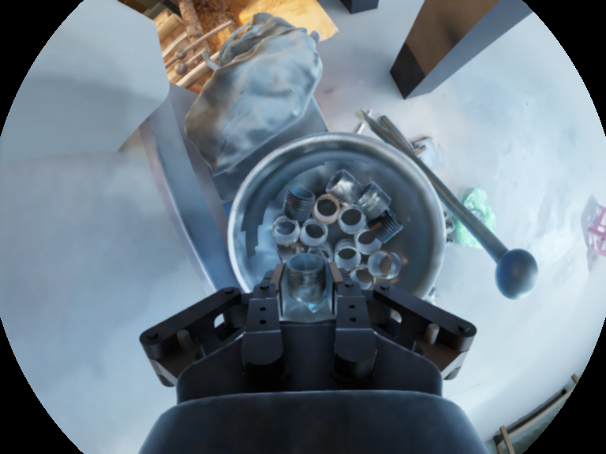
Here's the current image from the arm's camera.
Ranking the crumpled rag at <289, 70> and the spot at pixel <159, 79> by depth, the farther comes out as the crumpled rag at <289, 70>.
Of the spot at pixel <211, 344> and the steel sleeve at <312, 285>, the shallower in depth is the spot at pixel <211, 344>.
The range from the camera to the lever handle at <513, 275> is 11 centimeters.
Of the spot at pixel <106, 103> and the spot at pixel <415, 53>, the one with the larger depth is the spot at pixel <415, 53>.
Measured in 3D, the distance from the lever handle at <513, 275> to the spot at pixel <248, 134> is 24 centimeters.
Measured from the camera, the farther of the spot at pixel <160, 355> and the spot at pixel <418, 46> is the spot at pixel <418, 46>.
